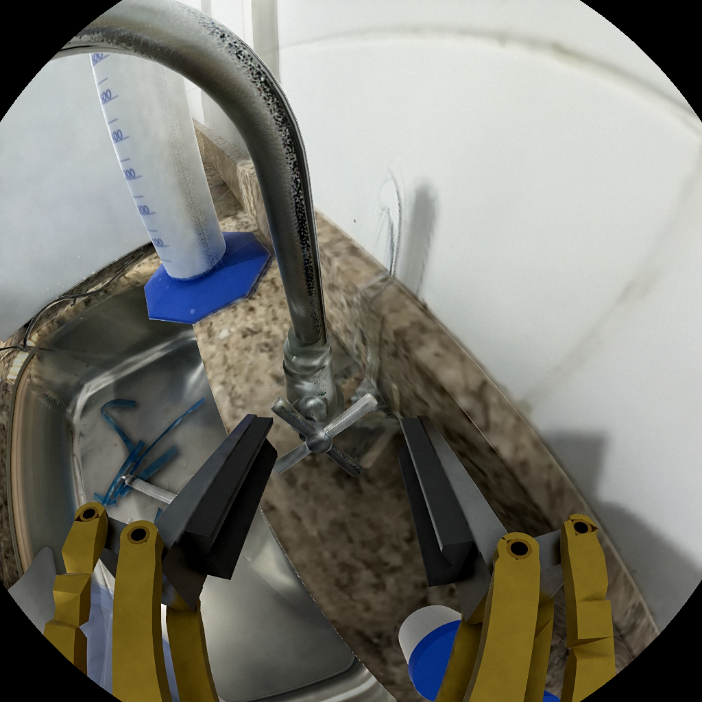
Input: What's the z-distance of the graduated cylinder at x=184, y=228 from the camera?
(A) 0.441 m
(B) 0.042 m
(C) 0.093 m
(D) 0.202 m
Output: D
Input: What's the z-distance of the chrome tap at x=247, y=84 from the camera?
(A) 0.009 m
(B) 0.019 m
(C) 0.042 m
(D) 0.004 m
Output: C
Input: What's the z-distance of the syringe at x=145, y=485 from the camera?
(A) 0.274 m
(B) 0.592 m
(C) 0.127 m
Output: A
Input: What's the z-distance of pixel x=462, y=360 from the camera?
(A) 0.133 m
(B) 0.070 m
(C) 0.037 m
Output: A
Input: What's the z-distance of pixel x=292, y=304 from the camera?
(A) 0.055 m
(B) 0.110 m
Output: B
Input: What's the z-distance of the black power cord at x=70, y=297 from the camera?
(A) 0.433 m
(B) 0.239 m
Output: B
